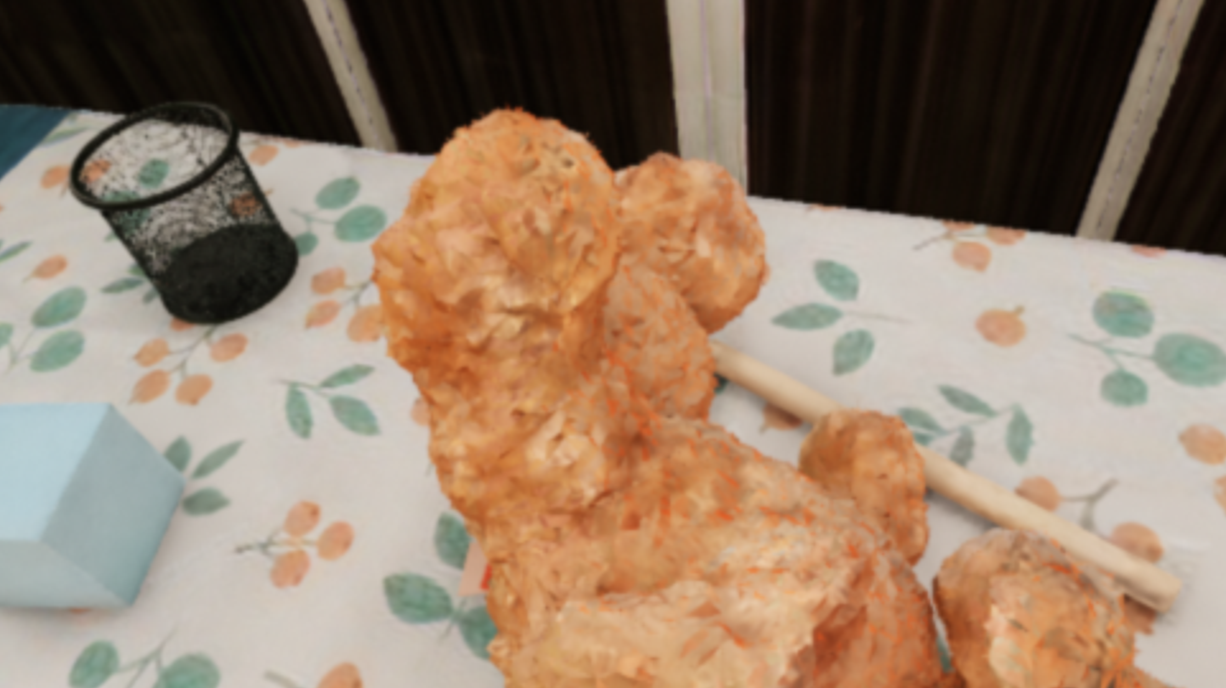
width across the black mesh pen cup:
8 centimeters.
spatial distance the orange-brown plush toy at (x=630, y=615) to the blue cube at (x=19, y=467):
31 centimeters.
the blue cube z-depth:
40 centimeters.
